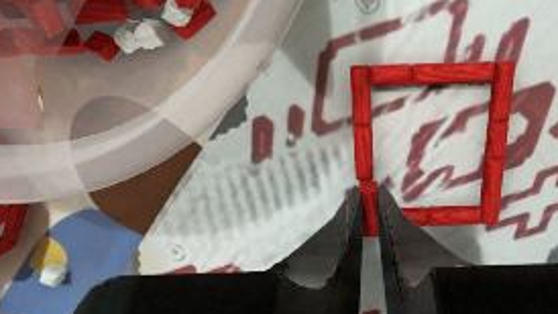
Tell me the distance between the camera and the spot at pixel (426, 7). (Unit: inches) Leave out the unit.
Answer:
5.1
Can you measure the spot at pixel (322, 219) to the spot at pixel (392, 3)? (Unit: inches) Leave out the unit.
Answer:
3.8
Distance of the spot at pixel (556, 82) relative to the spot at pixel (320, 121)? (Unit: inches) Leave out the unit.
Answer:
3.7
